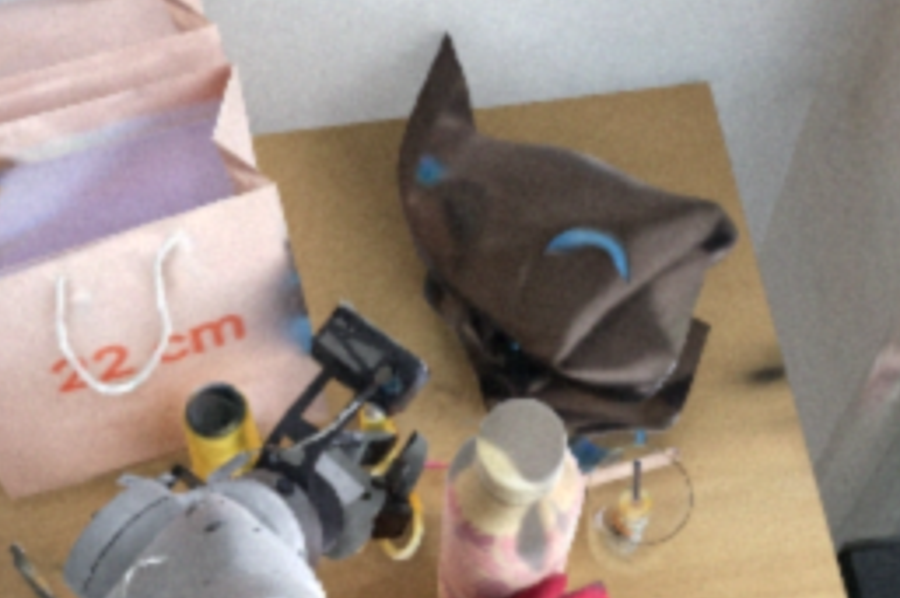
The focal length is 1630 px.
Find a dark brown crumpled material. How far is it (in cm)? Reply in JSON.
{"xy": [607, 344], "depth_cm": 108.8}
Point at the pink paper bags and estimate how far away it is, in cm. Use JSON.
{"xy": [33, 225], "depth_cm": 96.0}
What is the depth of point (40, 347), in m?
0.984
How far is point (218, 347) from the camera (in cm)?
104.8
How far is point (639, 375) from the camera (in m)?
1.083
